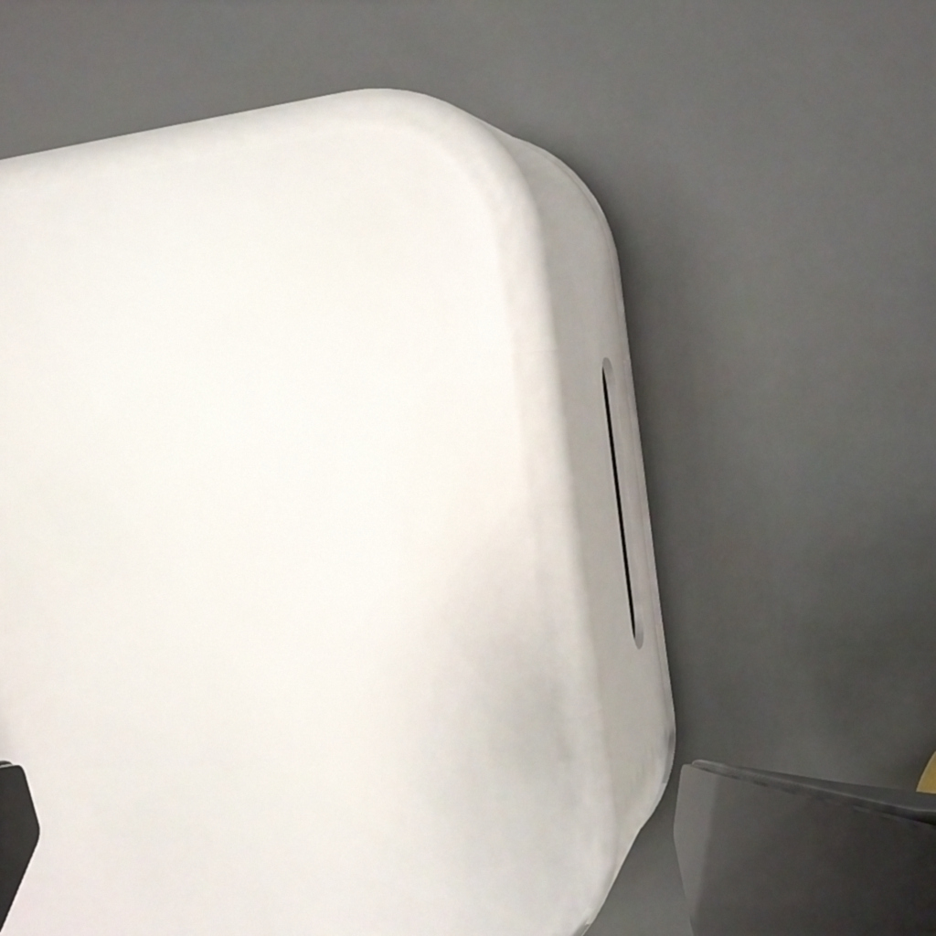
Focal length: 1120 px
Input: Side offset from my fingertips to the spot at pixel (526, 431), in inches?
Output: right: 0.9
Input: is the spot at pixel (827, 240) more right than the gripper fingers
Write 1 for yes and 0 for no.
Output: 1
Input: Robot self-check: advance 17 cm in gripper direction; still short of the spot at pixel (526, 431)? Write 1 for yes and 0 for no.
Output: 0
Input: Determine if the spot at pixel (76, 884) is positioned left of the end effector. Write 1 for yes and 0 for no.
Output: 1
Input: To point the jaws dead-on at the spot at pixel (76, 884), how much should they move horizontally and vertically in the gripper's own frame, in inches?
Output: left: 2.8 / down: 3.9
